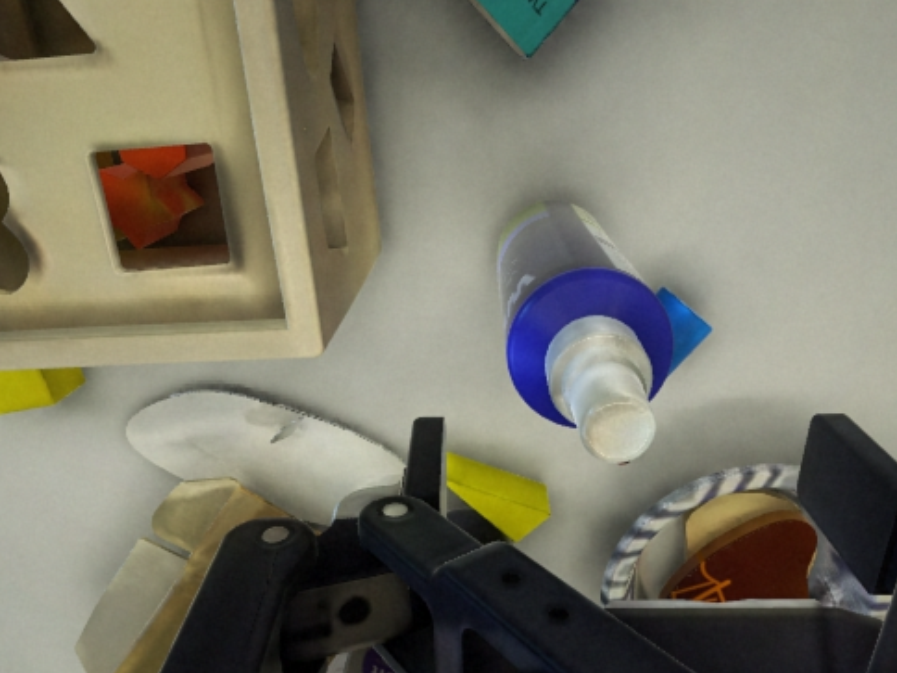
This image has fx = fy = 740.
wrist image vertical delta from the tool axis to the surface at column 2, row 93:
up 7.1 centimetres
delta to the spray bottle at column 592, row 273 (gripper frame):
left 0.0 centimetres, up 2.5 centimetres, forward 5.1 centimetres
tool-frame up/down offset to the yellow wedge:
down 11.7 centimetres
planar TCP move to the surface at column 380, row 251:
left 7.6 centimetres, up 0.4 centimetres
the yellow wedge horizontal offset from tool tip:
left 2.0 centimetres
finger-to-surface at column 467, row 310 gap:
19.3 centimetres
